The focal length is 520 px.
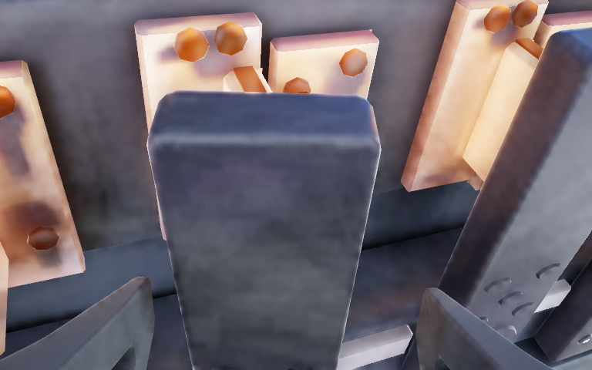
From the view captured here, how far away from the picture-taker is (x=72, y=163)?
110 mm

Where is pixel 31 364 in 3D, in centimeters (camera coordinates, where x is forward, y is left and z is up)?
(7.0, 3.6, -2.4)

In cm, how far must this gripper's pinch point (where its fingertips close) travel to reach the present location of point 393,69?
6.0

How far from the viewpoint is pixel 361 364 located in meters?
0.18

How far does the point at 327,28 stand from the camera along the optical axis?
11.0 cm

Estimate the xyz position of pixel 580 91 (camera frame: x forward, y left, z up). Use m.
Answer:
(0.099, -0.054, 0.018)

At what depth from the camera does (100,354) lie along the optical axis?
8.4cm

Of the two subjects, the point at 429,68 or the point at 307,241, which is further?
the point at 429,68

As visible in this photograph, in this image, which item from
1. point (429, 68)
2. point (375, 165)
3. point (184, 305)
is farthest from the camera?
point (429, 68)

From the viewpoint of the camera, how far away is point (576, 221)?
0.443 ft

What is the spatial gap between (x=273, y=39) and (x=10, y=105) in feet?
0.17

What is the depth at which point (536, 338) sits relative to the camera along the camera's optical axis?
0.22 m

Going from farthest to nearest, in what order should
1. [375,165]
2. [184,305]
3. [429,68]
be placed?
1. [429,68]
2. [184,305]
3. [375,165]

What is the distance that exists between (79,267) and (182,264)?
0.150 feet

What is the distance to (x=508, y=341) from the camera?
0.279ft

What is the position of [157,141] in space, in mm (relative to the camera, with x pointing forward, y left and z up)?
(74, 20, 6)

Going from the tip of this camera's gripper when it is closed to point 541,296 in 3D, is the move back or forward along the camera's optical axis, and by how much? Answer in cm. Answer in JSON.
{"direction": "forward", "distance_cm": 4.7}

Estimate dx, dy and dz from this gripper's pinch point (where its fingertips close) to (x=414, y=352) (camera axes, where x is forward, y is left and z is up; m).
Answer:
(0.067, -0.044, -0.032)

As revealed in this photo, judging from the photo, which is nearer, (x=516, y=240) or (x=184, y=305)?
(x=184, y=305)

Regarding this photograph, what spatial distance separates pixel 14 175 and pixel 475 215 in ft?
0.35

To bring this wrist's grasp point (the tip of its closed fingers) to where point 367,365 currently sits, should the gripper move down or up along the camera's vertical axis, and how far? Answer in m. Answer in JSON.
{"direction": "down", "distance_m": 0.039}

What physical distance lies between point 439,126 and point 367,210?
61 millimetres

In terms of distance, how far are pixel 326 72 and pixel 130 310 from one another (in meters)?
0.06

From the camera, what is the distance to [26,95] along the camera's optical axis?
0.09 metres

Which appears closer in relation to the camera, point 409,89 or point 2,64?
point 2,64

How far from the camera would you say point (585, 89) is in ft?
0.32

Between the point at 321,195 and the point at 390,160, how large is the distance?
68mm
